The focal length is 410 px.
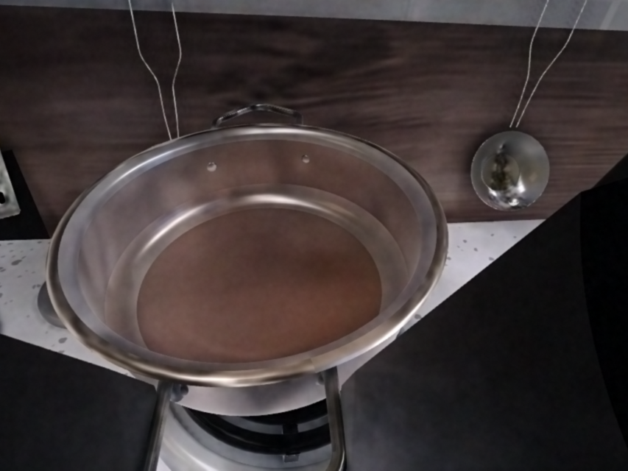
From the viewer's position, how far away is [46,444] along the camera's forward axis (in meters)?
0.041

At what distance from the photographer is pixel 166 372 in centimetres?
7.1

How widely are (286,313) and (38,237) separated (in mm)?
216

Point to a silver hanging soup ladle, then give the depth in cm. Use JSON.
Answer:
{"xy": [498, 168], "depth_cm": 26.5}

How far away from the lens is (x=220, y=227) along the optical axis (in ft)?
0.476

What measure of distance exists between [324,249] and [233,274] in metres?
0.031

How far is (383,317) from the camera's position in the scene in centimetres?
8.1

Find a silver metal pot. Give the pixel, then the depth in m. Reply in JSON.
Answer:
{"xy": [336, 249], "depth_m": 0.136}

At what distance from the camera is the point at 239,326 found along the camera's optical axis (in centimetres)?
11.3

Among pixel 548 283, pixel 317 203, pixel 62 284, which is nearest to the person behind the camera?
pixel 548 283

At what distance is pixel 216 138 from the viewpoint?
139mm

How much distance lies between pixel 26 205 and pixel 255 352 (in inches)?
8.22

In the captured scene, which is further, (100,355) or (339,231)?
(339,231)

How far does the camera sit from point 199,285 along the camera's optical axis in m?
0.124

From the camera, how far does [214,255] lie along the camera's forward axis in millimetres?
134

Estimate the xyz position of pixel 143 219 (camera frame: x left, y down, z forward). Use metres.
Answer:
(0.057, -0.005, 0.133)

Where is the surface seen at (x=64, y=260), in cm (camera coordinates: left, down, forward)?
(5.9, 0.6, 9.2)

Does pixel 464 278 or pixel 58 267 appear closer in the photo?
pixel 58 267

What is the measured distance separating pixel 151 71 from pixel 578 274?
21.5cm
